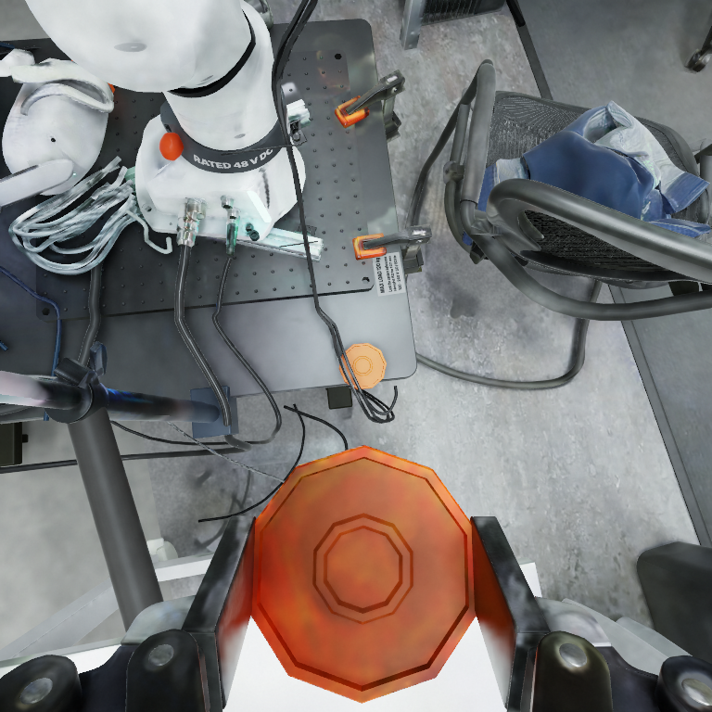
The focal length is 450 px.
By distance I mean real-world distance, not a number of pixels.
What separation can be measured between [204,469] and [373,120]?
3.394ft

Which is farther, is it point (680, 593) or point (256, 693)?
point (680, 593)

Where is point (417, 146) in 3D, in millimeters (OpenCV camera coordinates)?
(204, -691, 1500)

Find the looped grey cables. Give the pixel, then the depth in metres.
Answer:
[69,227], 0.600 metres

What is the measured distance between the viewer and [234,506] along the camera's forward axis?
1296 mm

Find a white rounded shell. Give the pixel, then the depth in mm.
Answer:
(71,97), 541 mm

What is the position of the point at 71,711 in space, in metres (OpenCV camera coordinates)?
(-0.047, 0.058, 0.074)

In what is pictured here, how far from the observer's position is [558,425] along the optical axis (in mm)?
1374

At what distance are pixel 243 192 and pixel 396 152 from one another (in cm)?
111.1

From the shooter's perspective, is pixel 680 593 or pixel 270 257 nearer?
pixel 270 257

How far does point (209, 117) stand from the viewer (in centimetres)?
41.6

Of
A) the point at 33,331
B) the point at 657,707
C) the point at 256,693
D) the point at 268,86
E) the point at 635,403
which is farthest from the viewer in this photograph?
the point at 635,403

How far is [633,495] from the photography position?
1.351 metres

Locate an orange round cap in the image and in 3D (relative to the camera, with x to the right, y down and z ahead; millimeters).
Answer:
(374,616), at (5, 68, 118)

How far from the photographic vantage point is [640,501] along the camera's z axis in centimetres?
134.9

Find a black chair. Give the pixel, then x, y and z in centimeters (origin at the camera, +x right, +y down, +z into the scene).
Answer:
[551,246], at (35.3, -19.9, 82.0)

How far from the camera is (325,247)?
64.0 centimetres

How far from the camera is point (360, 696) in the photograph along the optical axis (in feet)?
0.375

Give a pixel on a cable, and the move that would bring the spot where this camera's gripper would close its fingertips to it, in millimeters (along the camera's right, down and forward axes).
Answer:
(203, 365), offset (-197, -40, 450)

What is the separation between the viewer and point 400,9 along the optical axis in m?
1.580

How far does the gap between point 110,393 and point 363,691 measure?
0.273 m

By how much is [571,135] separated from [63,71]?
80.4cm
